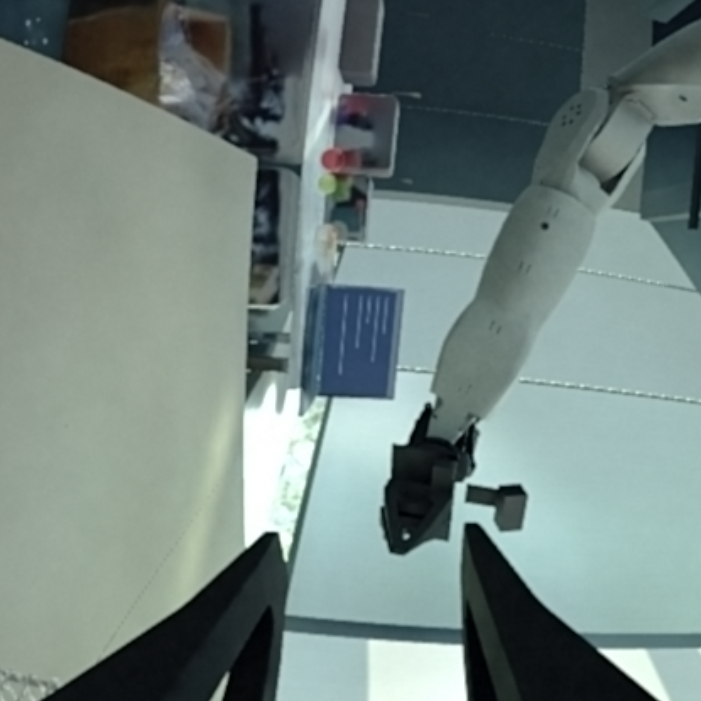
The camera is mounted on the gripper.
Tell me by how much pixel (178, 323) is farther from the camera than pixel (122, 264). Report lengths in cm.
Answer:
12.9
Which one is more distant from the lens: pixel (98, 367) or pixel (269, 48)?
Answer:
pixel (269, 48)
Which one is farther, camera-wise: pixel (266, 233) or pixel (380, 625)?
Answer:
pixel (266, 233)
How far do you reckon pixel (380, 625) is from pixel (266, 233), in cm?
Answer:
103.2
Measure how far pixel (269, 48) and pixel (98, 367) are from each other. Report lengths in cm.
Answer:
132.4
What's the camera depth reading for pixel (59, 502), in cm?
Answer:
34.6
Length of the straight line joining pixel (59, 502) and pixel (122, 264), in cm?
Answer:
17.5
